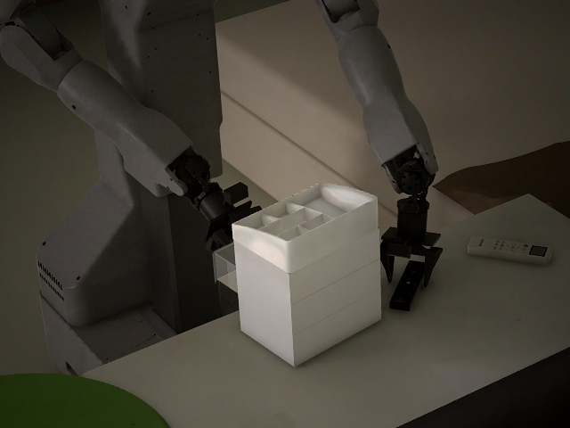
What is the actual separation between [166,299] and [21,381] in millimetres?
686

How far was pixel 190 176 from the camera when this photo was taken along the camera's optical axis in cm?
295.0

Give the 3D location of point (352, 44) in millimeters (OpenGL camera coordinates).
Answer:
(131, 331, -2938)

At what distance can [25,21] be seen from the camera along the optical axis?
2.990 metres

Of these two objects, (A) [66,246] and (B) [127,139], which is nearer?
(B) [127,139]

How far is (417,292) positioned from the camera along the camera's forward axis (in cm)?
291.0

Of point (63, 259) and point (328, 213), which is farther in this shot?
point (63, 259)

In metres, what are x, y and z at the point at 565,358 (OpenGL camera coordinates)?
(0.515, -0.266, -2.774)

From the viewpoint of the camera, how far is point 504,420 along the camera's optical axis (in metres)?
2.752

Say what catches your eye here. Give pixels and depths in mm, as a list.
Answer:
- black remote [407, 291]: 2899 mm
- white plastic organizer [331, 269]: 2700 mm
- white remote [500, 245]: 3012 mm

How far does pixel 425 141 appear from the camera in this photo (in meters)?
2.872

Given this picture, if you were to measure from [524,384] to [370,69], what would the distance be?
0.669 m

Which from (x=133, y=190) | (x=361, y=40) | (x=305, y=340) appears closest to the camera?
(x=305, y=340)

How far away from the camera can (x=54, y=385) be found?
2.723 meters

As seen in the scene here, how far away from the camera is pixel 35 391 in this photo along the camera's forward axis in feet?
8.892

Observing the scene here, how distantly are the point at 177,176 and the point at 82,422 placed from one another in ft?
1.864

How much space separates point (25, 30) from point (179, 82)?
0.327m

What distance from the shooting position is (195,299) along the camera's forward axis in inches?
132.98
